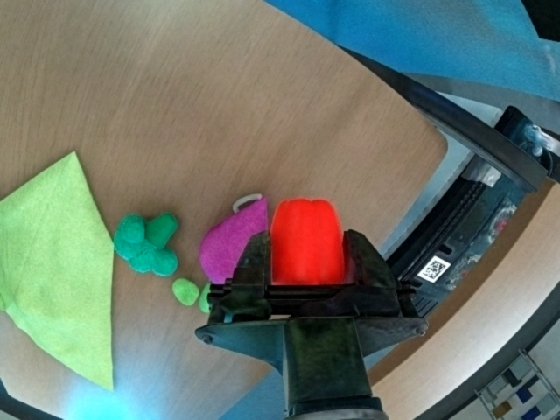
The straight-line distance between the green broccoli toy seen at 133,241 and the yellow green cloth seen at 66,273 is 9 cm.
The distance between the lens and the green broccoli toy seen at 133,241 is 19 cm.
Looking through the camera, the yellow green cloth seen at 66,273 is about 20 cm away.
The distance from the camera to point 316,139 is 21 cm.
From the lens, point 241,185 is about 22 cm away.
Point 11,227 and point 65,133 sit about 11 cm from each other.
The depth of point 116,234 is 19 cm.
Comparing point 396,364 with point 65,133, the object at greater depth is point 396,364.
